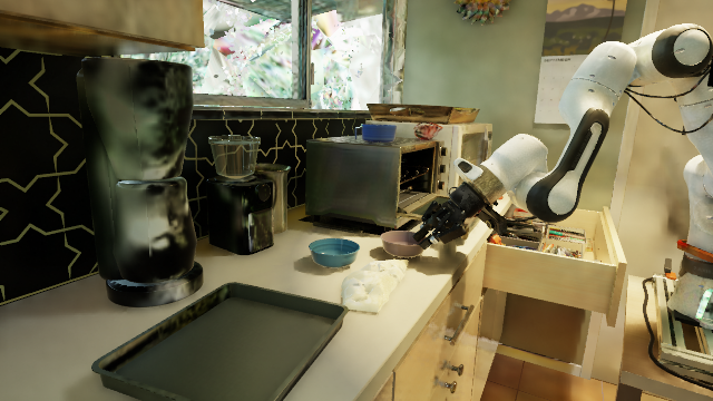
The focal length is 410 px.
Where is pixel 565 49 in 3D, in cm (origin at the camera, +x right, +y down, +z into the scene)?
(93.1, -67.3, 181.8)

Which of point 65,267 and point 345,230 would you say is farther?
point 345,230

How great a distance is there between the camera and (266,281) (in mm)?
839

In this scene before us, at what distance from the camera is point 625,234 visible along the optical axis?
1.867 metres

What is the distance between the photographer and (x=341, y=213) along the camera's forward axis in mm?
1203

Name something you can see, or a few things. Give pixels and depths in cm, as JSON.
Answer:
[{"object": "baking tray", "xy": [188, 358], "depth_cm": 57.5}, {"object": "coffee grinder", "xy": [228, 197], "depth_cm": 95.8}, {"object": "blue bowl", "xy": [344, 257], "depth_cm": 89.0}, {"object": "coffee maker", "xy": [150, 248], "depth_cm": 70.2}]

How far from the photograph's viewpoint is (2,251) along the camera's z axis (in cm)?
69.6

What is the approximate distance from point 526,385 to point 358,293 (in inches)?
64.36

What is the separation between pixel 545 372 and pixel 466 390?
1.006 m

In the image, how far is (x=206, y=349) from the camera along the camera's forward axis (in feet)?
1.958

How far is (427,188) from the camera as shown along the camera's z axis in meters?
1.421

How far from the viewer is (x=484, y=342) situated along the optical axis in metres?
1.558

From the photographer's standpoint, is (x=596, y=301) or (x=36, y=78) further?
(x=596, y=301)

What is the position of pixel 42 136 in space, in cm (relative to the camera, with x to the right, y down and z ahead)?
(-55.9, -11.4, 72.7)

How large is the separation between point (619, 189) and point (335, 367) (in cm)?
175.6

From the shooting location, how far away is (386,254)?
101.6cm

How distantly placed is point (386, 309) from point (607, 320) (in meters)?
0.842

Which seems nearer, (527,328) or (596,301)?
(596,301)
